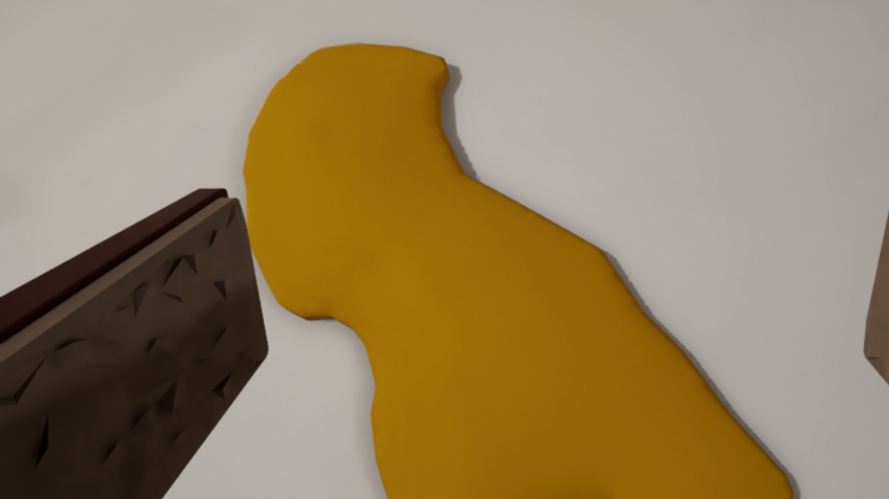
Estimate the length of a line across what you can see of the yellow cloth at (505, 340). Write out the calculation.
Physical size: about 15.4 cm
Opposite edges: (374, 447), (608, 257)
Size in pixels = sqrt((608 - 374)^2 + (447 - 257)^2) = 301 px
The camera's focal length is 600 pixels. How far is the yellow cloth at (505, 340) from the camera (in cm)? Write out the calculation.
Distance = focal length * physical size / size in pixels = 600 * 15.4 / 301 = 30.7 cm
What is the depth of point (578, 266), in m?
0.323
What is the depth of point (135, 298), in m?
0.053
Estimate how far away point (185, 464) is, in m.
0.061
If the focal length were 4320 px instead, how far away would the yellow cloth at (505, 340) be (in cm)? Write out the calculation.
Distance = focal length * physical size / size in pixels = 4320 * 15.4 / 301 = 221.0 cm
